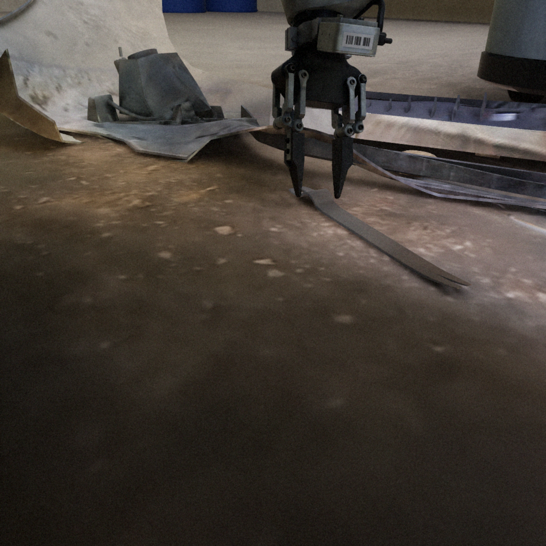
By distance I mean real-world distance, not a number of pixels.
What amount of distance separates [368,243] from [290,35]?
21.3 centimetres

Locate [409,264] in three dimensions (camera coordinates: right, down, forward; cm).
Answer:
(10.5, -0.6, 40.2)

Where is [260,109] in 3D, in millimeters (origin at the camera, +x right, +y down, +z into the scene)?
(-22, -287, 910)

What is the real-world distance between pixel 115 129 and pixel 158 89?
8.8cm

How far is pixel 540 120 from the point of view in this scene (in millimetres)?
701

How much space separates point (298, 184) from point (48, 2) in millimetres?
720

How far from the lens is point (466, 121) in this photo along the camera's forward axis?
29.58 inches

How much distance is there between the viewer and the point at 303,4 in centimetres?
47.8

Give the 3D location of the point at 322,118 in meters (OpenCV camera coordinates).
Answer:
(0.071, -0.221, 0.744)

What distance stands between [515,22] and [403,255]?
2.201 ft

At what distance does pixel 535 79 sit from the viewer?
33.63 inches

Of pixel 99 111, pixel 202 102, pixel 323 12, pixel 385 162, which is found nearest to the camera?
pixel 323 12

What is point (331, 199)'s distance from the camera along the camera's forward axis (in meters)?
0.52

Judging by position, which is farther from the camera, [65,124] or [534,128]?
[65,124]

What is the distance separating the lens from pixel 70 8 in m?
0.95

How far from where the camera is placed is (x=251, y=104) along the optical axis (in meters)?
0.93

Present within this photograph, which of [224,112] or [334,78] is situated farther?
[224,112]

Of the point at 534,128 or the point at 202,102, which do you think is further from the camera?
the point at 202,102

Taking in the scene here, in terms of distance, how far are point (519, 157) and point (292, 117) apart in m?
0.30

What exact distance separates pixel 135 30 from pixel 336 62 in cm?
67.6

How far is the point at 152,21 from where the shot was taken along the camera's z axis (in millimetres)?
1058

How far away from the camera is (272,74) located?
496 mm

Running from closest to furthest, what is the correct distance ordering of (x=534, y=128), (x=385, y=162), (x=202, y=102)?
(x=385, y=162)
(x=534, y=128)
(x=202, y=102)
